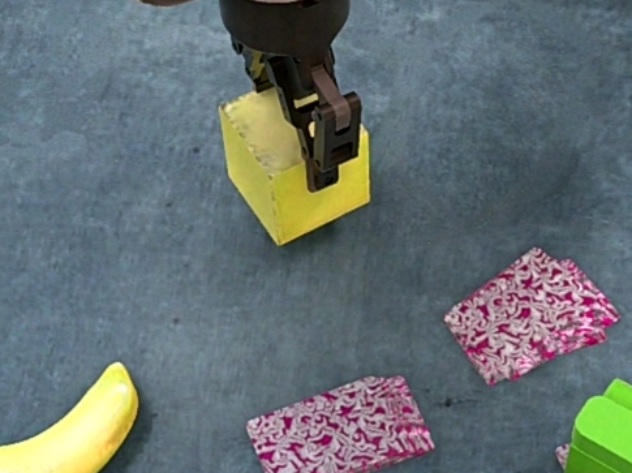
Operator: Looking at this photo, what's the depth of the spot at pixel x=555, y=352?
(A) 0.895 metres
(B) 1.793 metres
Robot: (A)
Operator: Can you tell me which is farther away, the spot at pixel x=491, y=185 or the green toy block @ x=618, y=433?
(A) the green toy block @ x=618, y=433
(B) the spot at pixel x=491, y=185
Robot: (B)
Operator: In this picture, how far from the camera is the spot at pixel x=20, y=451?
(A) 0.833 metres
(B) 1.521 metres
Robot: (A)
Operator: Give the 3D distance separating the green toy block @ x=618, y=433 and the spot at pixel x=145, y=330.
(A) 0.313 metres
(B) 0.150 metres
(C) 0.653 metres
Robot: (A)
